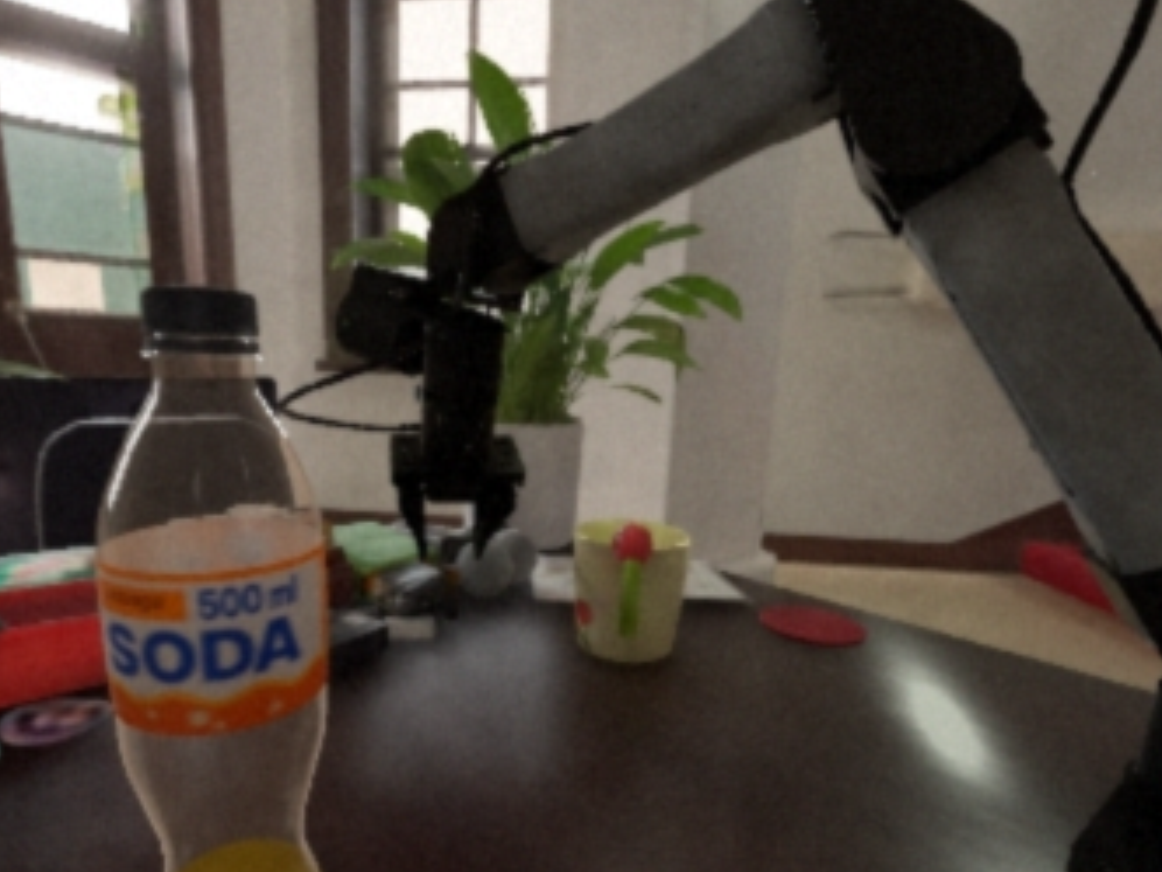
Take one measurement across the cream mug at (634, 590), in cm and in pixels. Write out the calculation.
Real span ≈ 8.1 cm
Edges: (574, 590), (682, 590)
Apparent span = 682 - 574 = 108 px
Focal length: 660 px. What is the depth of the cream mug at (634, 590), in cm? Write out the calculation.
Distance = focal length * real span / apparent span = 660 * 8.1 / 108 = 49.5 cm
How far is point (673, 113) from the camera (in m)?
0.364
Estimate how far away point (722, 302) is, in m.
0.890
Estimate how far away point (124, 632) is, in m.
0.170
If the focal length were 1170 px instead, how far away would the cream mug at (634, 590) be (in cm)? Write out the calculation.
Distance = focal length * real span / apparent span = 1170 * 8.1 / 108 = 87.8 cm
